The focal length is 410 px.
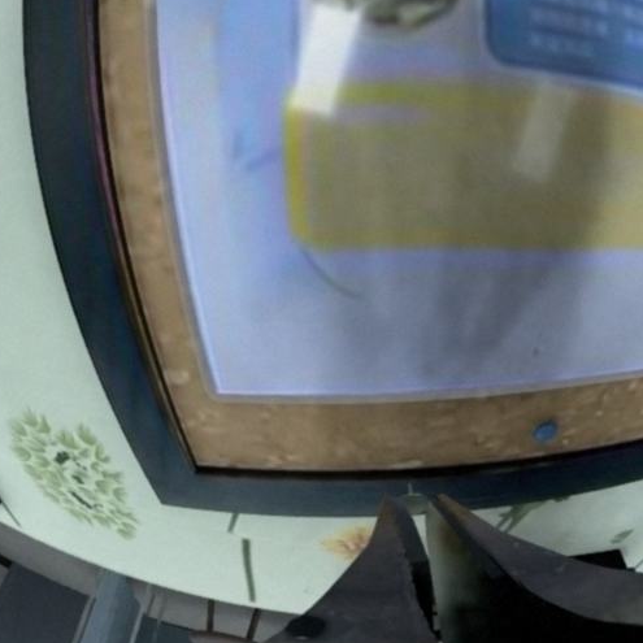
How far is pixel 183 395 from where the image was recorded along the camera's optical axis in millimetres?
134

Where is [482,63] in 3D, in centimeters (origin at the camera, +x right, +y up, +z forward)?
(3.6, 5.9, 7.6)

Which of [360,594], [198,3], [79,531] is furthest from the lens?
[79,531]

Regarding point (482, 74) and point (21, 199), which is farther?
point (21, 199)

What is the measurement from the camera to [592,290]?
101mm

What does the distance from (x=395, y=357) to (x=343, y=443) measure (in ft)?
0.135

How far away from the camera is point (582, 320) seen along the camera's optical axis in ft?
0.349

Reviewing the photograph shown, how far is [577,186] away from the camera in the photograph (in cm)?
8.7

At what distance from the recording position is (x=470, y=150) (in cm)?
8.6

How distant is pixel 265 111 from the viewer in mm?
86

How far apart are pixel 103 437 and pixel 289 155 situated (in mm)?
153

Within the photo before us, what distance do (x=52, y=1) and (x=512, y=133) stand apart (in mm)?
125

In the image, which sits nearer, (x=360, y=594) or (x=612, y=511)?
(x=360, y=594)

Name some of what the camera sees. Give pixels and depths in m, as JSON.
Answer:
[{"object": "cork board", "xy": [122, 317], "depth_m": 0.115}]

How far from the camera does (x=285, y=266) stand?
0.347 ft

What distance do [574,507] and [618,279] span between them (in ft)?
0.475

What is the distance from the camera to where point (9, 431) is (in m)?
0.181

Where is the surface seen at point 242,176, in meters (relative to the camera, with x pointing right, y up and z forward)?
(-0.020, 0.035, 0.095)
